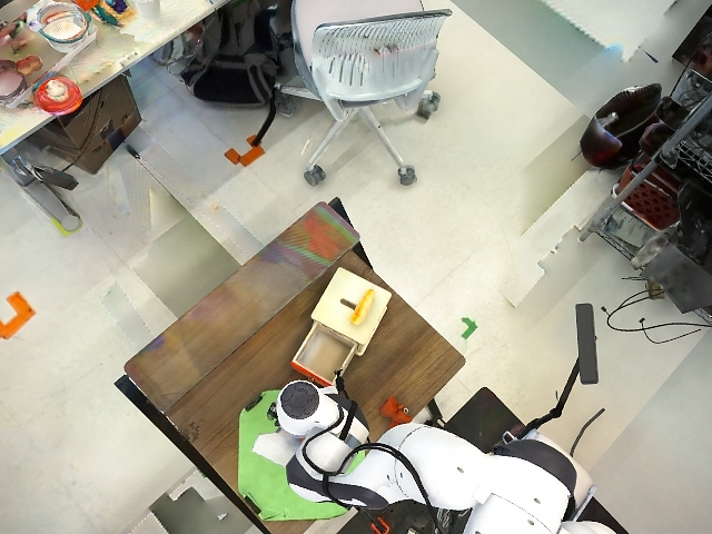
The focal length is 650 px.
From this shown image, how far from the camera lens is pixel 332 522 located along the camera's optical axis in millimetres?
2161

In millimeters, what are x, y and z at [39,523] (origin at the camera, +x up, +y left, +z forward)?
(-821, 1013, 2088)

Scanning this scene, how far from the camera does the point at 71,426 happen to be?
7.227 ft

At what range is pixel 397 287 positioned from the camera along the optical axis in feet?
8.146

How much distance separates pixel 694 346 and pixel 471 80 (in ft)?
4.665

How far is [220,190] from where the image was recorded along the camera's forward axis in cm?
256.9

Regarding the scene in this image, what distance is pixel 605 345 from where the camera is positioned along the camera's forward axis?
2.467m

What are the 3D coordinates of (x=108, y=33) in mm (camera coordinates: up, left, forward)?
(740, 786, 2071)

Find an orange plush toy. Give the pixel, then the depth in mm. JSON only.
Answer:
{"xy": [391, 404], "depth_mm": 1564}

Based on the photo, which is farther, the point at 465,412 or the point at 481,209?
the point at 481,209

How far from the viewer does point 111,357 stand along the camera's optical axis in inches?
90.46

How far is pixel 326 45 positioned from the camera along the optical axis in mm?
2049

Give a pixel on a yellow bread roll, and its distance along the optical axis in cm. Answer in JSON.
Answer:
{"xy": [354, 319], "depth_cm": 154.2}

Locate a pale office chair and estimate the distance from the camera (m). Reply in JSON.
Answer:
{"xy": [389, 59], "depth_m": 2.133}

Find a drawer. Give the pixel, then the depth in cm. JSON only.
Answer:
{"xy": [328, 353], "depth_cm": 162.8}

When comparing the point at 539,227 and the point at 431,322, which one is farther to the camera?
the point at 539,227

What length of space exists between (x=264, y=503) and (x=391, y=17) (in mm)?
1331

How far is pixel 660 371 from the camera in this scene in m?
2.448

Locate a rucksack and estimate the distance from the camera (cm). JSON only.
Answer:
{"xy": [226, 78], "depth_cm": 264.0}

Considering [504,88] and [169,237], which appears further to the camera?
[504,88]

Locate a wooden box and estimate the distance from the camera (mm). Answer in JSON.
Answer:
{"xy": [333, 299], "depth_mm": 1579}

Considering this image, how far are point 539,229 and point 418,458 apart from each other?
186.9 centimetres

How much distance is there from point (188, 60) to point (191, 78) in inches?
6.35
